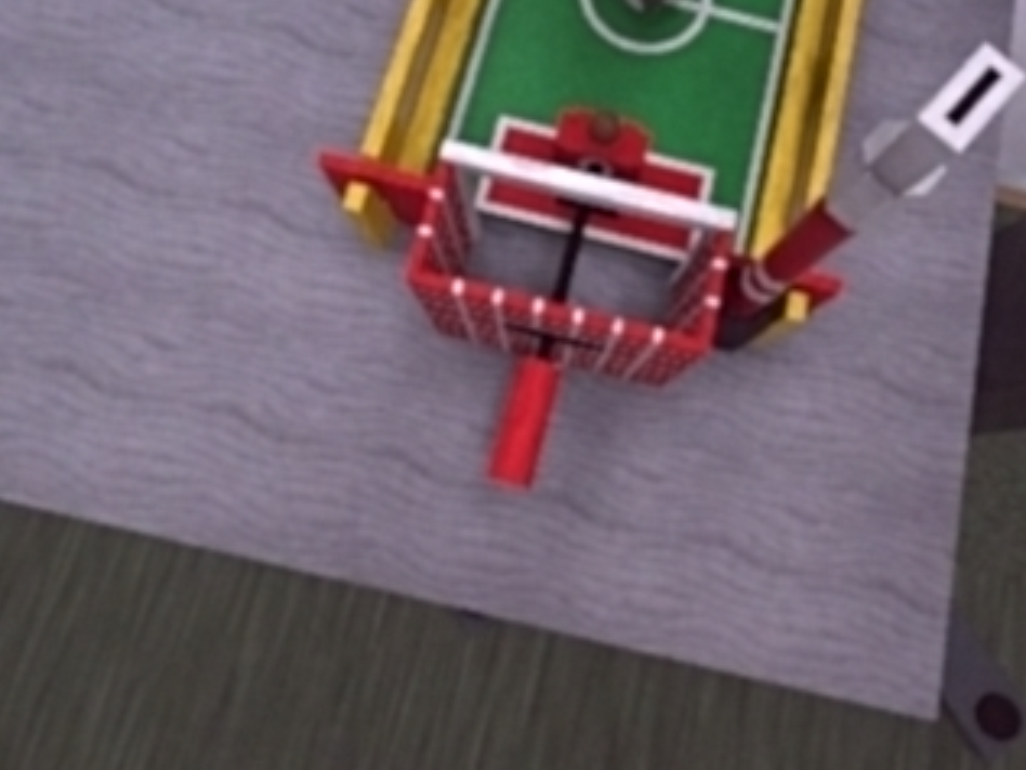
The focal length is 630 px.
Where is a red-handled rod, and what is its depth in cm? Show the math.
Location: (517, 472)
Edge pixels: (508, 483), (548, 335)
Span in the image = √((548 − 508)² + (483 − 335)²) = 153 px
Physical span ≈ 4.9 cm
Distance = focal length × physical span ÷ span in the image = 630 × 4.9 ÷ 153 = 20.2 cm
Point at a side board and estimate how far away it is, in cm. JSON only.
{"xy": [832, 30], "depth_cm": 24.7}
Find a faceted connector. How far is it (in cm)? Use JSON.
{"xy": [926, 147], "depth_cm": 10.8}
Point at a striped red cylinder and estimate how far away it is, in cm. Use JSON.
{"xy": [771, 281], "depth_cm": 18.5}
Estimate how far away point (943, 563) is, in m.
0.244
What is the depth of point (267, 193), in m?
0.256
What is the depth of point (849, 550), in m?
0.243
